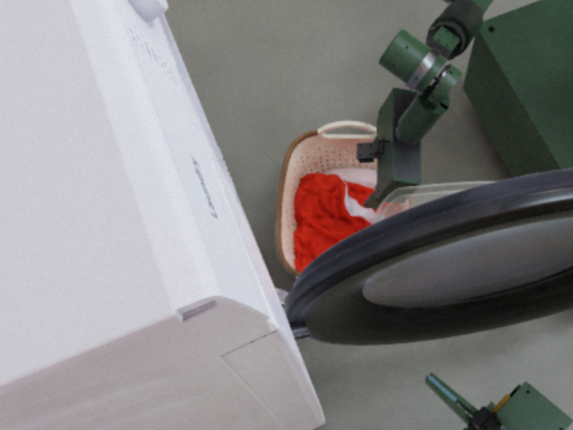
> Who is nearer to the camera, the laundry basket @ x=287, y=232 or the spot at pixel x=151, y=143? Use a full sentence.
Comparing the laundry basket @ x=287, y=232 and the spot at pixel x=151, y=143, the smaller distance from the camera belongs to the spot at pixel x=151, y=143.
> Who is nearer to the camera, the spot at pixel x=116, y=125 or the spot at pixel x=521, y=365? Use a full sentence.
Comparing the spot at pixel x=116, y=125 and the spot at pixel x=521, y=365, the smaller distance from the camera belongs to the spot at pixel x=116, y=125.
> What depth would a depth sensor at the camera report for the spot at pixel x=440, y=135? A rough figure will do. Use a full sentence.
The spot at pixel x=440, y=135 has a depth from the camera of 5 feet.
